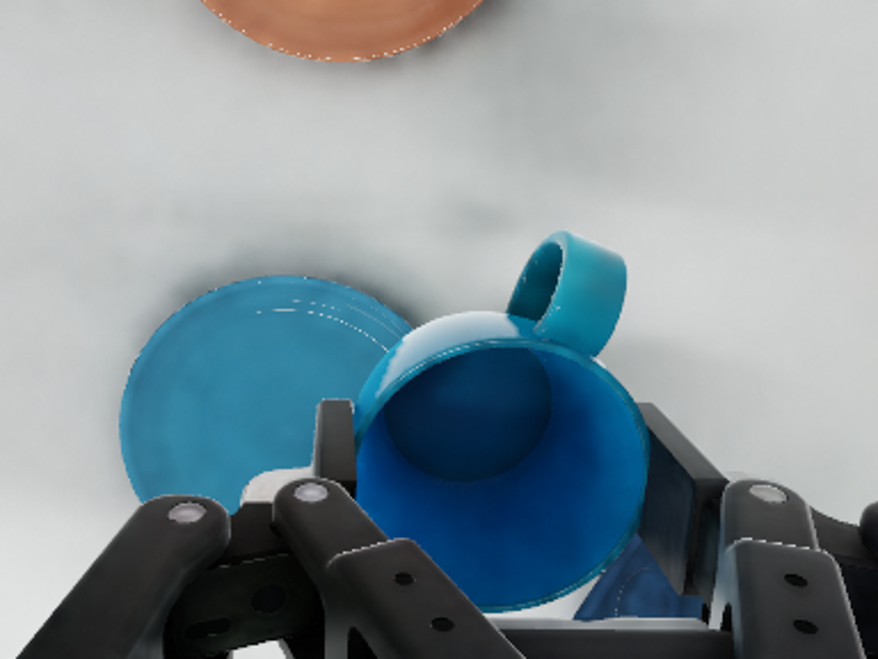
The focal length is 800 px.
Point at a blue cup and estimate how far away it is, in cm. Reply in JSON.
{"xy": [442, 422], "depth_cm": 18.8}
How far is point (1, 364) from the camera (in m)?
0.237
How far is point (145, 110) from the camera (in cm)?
21.5
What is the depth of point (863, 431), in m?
0.241
